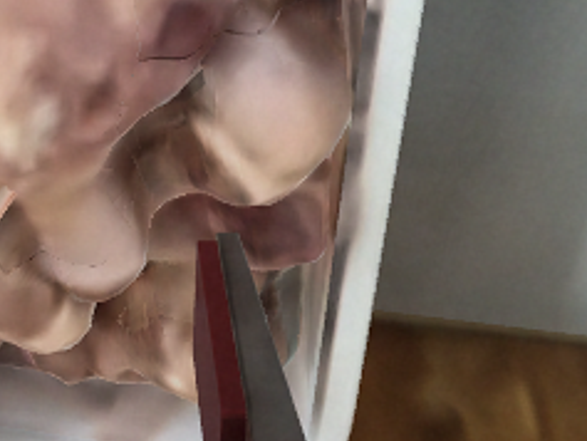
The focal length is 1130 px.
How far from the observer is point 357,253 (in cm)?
34.1

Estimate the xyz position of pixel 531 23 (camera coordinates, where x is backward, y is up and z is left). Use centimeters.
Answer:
(-40.0, 6.7, -8.0)

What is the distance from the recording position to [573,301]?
48.2cm

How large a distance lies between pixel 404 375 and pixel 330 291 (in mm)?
125

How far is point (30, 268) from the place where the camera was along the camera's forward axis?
318 mm

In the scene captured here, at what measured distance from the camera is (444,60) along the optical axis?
410mm

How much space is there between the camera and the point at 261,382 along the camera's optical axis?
142mm

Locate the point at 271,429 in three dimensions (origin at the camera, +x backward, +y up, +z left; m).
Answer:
(-0.134, -0.024, 0.003)

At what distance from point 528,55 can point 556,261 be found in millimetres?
97

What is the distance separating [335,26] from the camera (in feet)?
1.02

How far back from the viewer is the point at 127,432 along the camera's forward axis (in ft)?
1.33

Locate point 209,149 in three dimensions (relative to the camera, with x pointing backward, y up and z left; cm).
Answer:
(-29.7, 1.9, 2.2)

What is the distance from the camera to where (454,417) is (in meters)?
0.45

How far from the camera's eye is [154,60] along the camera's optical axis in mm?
270
